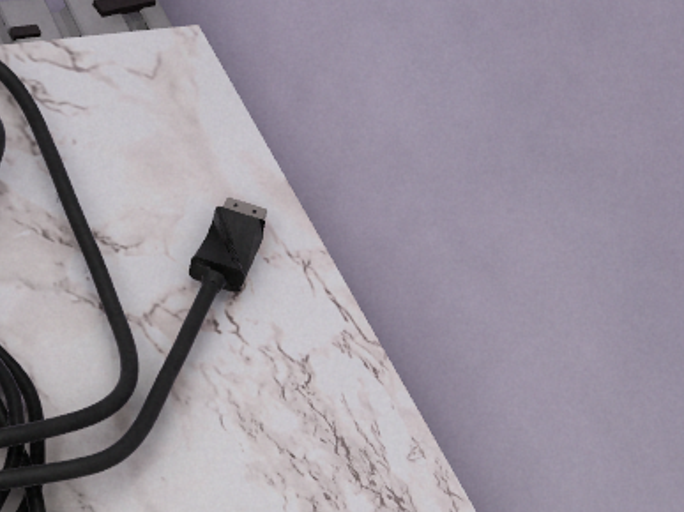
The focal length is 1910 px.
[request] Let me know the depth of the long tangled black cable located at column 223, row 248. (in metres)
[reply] About 0.688 meters.
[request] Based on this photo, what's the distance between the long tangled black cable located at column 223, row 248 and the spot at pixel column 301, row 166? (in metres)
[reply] It's about 0.054 meters.
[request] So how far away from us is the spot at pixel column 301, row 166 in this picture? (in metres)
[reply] That's 0.724 meters.
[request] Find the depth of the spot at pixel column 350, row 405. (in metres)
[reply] Its depth is about 0.659 meters.
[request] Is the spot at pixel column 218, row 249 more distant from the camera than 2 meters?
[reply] Nope.
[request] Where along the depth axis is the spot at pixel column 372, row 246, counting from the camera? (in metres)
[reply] 0.679 meters or so.
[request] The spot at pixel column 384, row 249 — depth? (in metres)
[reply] Maybe 0.670 meters.
